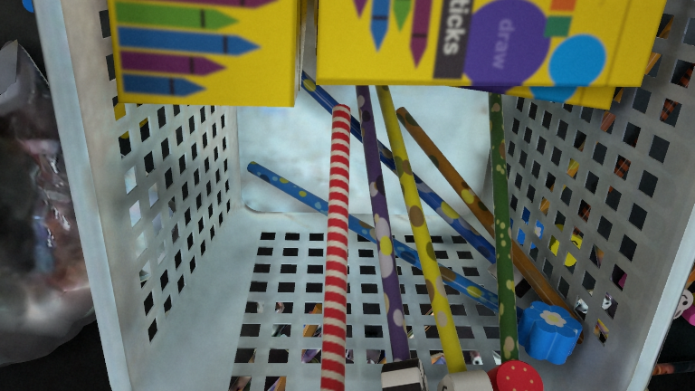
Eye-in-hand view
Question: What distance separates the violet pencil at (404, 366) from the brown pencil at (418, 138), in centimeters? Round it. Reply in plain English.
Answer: The distance from the violet pencil at (404, 366) to the brown pencil at (418, 138) is 13 centimeters.

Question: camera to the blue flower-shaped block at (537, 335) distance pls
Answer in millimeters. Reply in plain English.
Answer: The blue flower-shaped block at (537, 335) is at a depth of 216 millimeters.

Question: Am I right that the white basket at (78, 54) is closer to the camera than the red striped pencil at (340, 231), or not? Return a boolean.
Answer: true

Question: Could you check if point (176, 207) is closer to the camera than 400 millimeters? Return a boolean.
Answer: true

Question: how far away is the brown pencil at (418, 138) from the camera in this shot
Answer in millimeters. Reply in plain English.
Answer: In camera coordinates, the brown pencil at (418, 138) has a depth of 289 millimeters.

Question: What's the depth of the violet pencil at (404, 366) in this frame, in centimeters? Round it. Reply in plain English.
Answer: Relative to the camera, the violet pencil at (404, 366) sits at a depth of 20 centimeters.

